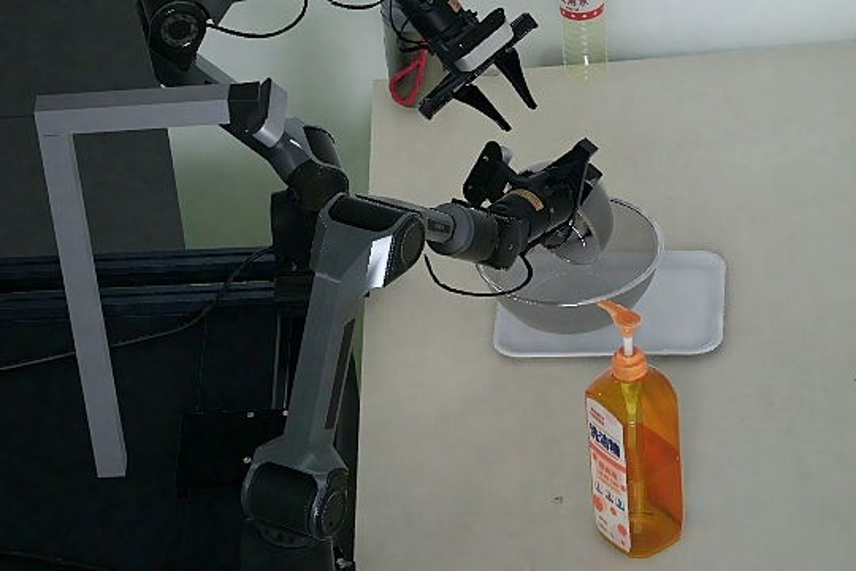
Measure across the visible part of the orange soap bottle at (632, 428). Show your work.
Physical size ≈ 9.9 cm
Endpoints: (588, 431), (679, 425)
Size in pixels = sqrt((679 - 588)^2 + (431 - 425)^2) = 91 px
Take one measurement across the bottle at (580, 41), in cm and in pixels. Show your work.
Physical size ≈ 5.5 cm
Endpoints: (562, 43), (606, 40)
Size in pixels = sqrt((606 - 562)^2 + (43 - 40)^2) = 44 px
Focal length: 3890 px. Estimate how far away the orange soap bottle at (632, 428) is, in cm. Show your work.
Distance = focal length * physical size / size in pixels = 3890 * 9.9 / 91 = 423.2 cm
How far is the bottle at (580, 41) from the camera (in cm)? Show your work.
Distance = focal length * physical size / size in pixels = 3890 * 5.5 / 44 = 486.2 cm
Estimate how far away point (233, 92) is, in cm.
402.5
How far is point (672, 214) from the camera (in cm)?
462.5
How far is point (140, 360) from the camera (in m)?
4.468
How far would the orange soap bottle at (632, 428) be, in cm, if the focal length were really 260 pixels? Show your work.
Distance = focal length * physical size / size in pixels = 260 * 9.9 / 91 = 28.3 cm
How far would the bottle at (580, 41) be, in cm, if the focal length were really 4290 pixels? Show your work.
Distance = focal length * physical size / size in pixels = 4290 * 5.5 / 44 = 536.2 cm
